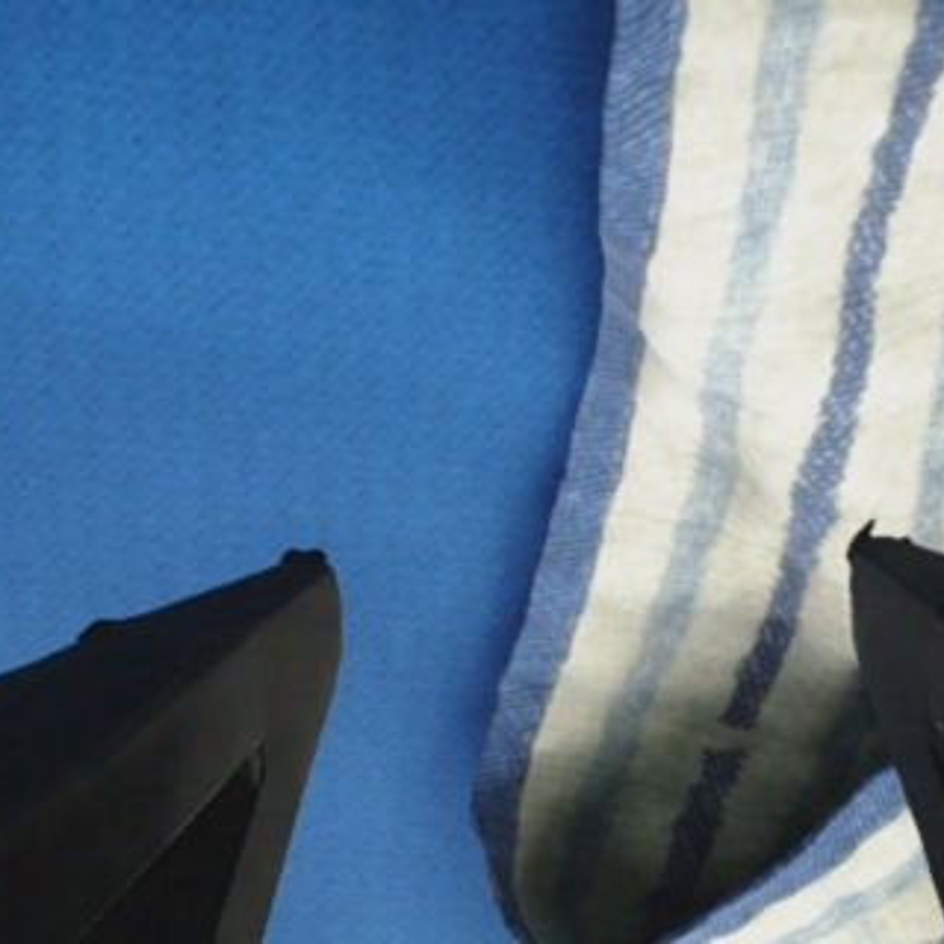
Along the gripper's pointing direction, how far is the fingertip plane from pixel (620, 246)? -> 2.3 centimeters
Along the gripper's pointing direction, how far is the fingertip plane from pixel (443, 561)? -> 4.3 centimeters
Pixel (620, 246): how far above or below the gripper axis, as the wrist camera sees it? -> Up by 2.6 centimeters
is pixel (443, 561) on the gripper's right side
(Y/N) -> N
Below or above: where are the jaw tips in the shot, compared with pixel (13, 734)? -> Above
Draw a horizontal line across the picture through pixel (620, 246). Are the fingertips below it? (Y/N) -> Y
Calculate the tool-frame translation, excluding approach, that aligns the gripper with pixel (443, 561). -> Left by 1.7 centimeters; down by 2.2 centimeters
